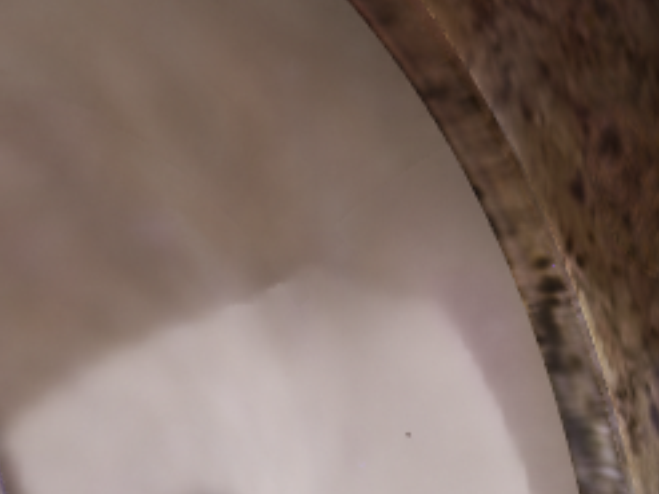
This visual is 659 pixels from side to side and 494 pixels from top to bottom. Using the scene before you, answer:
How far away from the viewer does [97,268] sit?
0.262 meters

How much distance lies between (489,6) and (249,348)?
0.169 m

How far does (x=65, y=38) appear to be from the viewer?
232 millimetres

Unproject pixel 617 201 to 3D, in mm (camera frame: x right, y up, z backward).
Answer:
(97, 13, -279)

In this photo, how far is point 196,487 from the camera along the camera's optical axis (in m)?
0.294

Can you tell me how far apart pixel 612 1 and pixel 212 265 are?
0.631 ft

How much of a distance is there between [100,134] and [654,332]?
214mm

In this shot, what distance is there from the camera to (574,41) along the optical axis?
288 millimetres

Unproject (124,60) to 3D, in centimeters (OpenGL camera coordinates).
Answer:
(-7.8, 6.8, -24.7)

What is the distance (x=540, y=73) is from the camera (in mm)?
263

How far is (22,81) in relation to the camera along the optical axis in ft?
0.748

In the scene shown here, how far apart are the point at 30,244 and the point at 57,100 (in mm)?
53

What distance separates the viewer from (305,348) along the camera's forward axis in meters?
0.333

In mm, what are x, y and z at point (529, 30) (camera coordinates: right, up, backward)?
(62, 71, -265)

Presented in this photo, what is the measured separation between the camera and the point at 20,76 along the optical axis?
0.743 feet

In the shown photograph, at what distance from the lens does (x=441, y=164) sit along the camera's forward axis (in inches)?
11.05
